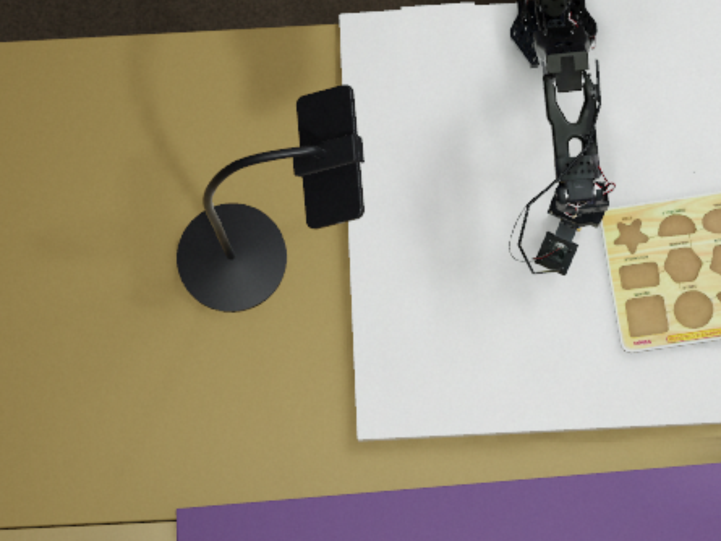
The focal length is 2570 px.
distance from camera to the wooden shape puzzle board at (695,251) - 321cm.
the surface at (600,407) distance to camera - 318cm.
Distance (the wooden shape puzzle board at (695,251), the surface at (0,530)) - 93cm.
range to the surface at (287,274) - 326cm.
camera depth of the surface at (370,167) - 326cm.
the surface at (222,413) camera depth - 322cm.
